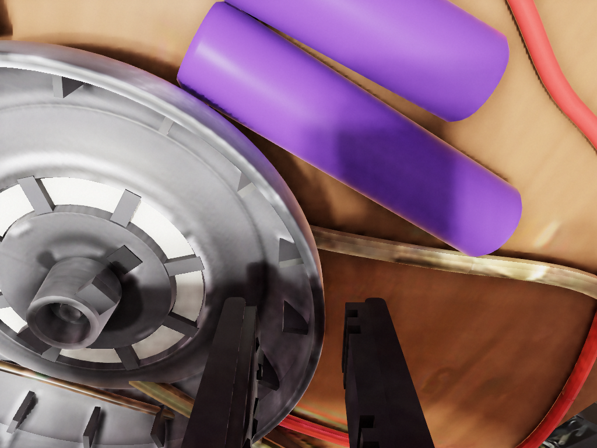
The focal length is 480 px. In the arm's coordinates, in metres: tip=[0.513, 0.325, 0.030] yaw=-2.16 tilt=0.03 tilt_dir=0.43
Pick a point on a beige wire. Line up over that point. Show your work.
Beige wire: at (441, 255)
Spot straight below the gripper: (305, 292)
Offset right in the image ≈ 0.029 m
Offset up in the image ≈ 0.006 m
Image right, in the arm's axes = (cos(yaw), sin(yaw)) = (cos(-2.16), sin(-2.16)) = (-0.556, -0.831)
Image up, in the arm's axes = (-sin(yaw), cos(yaw)) = (0.831, -0.556)
Move = offset right × image right + offset up × image up = 0.029 × (-0.556, -0.831) + 0.006 × (0.831, -0.556) = (-0.011, -0.027) m
New position = tip + move = (0.513, 0.325) + (-0.011, -0.027) = (0.502, 0.298) m
Length of the move = √((-0.011)² + (-0.027)²) = 0.029 m
Lined up before the move (within 0.02 m)? 0.029 ≥ 0.02, so no
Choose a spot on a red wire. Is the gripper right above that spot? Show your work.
Red wire: at (532, 19)
Spot straight below the gripper: (305, 292)
Offset right in the image ≈ 0.039 m
Offset up in the image ≈ 0.054 m
Image right, in the arm's axes = (cos(yaw), sin(yaw)) = (cos(-2.16), sin(-2.16)) = (-0.556, -0.831)
Image up, in the arm's axes = (-sin(yaw), cos(yaw)) = (0.831, -0.556)
Move = offset right × image right + offset up × image up = 0.039 × (-0.556, -0.831) + 0.054 × (0.831, -0.556) = (0.023, -0.062) m
New position = tip + move = (0.513, 0.325) + (0.023, -0.062) = (0.536, 0.263) m
Length of the move = √(0.023² + (-0.062)²) = 0.066 m
Lined up (within 0.02 m)? 0.066 ≥ 0.02, so no
